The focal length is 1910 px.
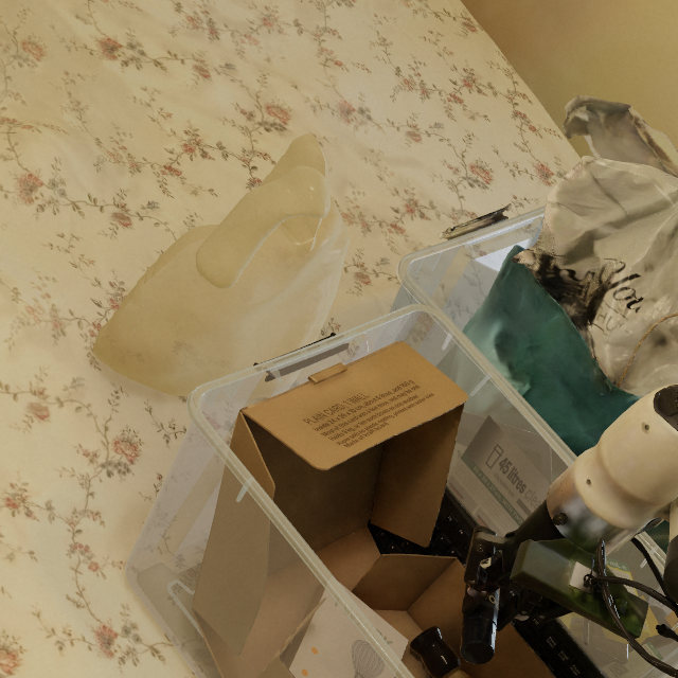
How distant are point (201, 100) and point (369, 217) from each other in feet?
0.879

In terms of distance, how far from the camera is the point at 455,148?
269.1cm

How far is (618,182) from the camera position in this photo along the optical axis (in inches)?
83.52

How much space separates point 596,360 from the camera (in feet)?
6.760

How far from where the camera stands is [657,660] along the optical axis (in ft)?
5.577

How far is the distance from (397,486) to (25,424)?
0.407 meters

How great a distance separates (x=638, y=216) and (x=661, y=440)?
1.647 ft

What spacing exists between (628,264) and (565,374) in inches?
5.49

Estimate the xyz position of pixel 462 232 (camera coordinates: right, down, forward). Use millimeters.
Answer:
(144, -125, 2233)

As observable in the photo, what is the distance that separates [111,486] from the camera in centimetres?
199.5

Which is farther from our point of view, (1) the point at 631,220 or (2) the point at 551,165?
(2) the point at 551,165

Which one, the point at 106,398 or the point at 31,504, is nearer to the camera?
the point at 31,504

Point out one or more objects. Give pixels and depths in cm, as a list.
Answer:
- translucent plastic bag (201, 282): 197.1 cm

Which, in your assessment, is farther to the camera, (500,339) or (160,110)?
(160,110)

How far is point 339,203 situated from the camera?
251.0cm

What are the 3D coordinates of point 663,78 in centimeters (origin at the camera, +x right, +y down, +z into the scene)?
(51.3, -41.1, 301.5)

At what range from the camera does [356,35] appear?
2.722 metres

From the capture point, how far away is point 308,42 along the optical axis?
2662 mm
